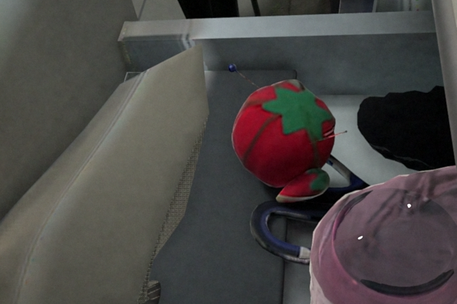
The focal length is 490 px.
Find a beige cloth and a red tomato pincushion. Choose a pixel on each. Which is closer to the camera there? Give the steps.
Beige cloth: pixel (118, 180), depth: about 17.9 cm
Red tomato pincushion: pixel (279, 144), depth: about 21.2 cm
Compare the depths: 17.9 < 21.2
Closer: beige cloth
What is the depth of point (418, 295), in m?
0.122
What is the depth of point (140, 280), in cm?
15.6
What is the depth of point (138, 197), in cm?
17.3
